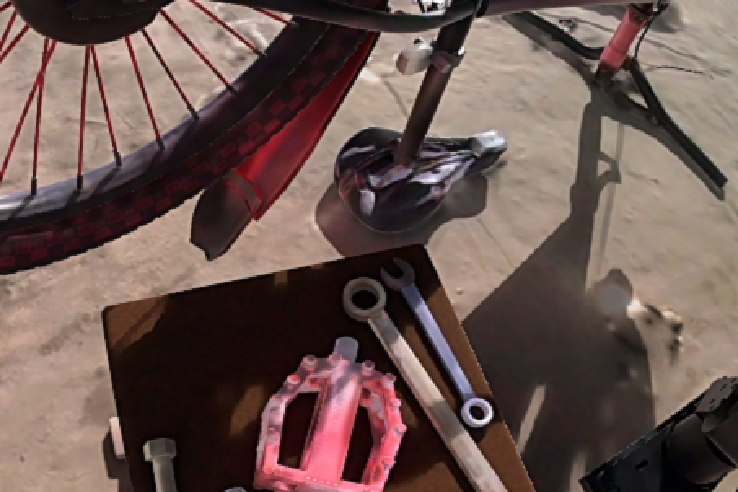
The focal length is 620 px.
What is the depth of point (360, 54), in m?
0.51
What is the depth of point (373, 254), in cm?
41.3
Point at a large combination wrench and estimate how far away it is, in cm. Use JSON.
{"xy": [466, 455], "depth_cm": 33.9}
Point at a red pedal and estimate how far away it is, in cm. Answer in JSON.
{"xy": [320, 473], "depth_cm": 30.0}
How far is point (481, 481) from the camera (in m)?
0.33
